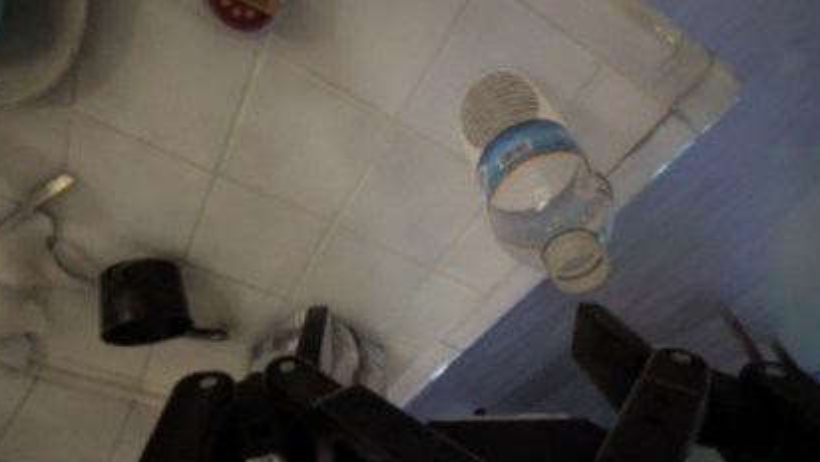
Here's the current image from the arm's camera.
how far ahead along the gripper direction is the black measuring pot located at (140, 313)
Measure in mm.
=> 198 millimetres forward.
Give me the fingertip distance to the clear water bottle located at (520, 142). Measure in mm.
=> The fingertips are 127 millimetres from the clear water bottle located at (520, 142).
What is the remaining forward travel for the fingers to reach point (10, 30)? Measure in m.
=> Around 0.195 metres forward.
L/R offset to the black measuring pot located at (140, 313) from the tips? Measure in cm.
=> Probably 22.0 centimetres to the left.
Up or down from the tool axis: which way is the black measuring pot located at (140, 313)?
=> To aim directly at the black measuring pot located at (140, 313), the end effector must shift, in its own frame, down.
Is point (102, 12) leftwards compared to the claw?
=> yes
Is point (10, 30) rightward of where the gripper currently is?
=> no
